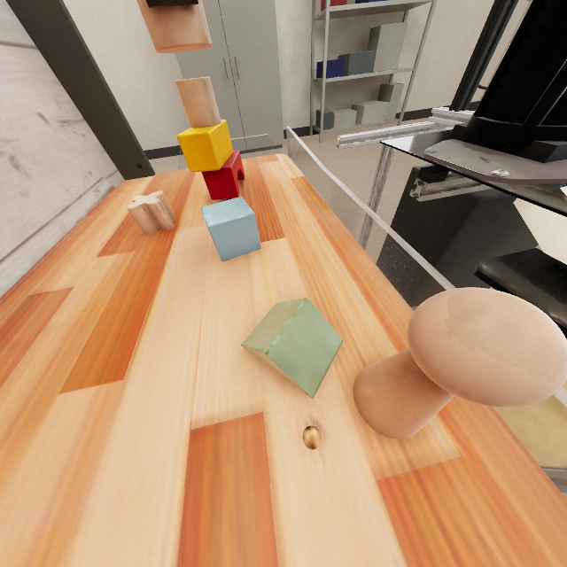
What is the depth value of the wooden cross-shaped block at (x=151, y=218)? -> 16.3 centimeters
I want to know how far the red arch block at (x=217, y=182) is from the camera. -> 19.0 centimeters
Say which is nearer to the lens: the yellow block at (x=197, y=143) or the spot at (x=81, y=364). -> the spot at (x=81, y=364)
